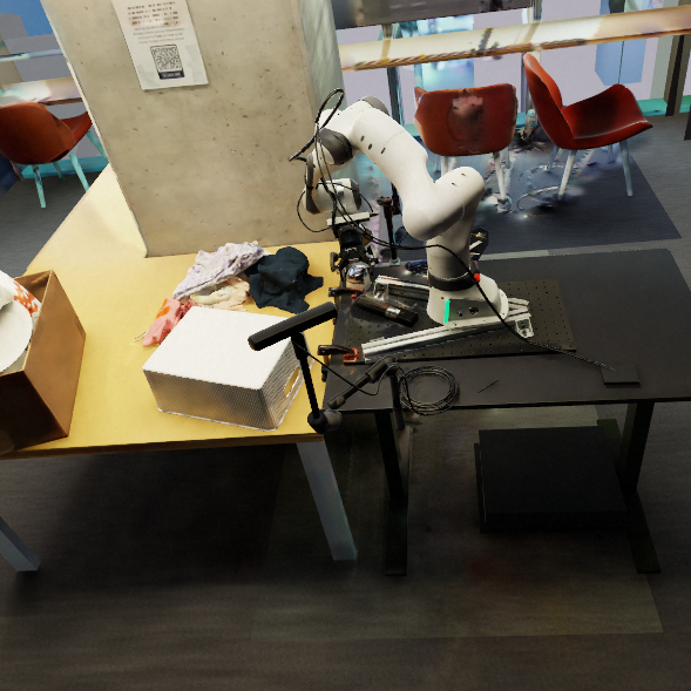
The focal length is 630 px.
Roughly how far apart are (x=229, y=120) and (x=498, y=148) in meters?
1.917

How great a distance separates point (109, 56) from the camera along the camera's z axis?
1956 mm

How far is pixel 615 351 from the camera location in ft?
5.224

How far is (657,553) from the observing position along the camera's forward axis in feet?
6.697

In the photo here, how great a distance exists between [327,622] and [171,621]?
0.520 m

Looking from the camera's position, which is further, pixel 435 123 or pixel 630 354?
pixel 435 123

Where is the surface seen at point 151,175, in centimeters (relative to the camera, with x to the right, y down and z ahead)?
(-67.5, -59.8, 222.8)

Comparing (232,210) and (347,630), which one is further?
(232,210)

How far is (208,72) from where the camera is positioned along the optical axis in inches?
77.32

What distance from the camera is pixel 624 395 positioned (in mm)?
1483

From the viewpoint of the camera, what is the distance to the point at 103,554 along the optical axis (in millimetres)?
2403

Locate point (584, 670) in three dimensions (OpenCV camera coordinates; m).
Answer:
(0.685, 0.925, 1.837)

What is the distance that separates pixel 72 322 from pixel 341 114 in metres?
1.091

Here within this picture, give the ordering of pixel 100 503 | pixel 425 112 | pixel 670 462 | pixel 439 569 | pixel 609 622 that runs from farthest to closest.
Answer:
pixel 425 112 > pixel 100 503 > pixel 670 462 > pixel 439 569 > pixel 609 622

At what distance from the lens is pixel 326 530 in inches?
82.76

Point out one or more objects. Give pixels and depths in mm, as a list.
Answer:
- patterned clothing (216, 266): 2162 mm
- dark blue shirt (284, 280): 2056 mm
- brown cardboard box (18, 417): 1733 mm
- chair (489, 124): 3327 mm

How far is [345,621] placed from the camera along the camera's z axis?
206.5 cm

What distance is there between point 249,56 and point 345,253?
67.3 cm
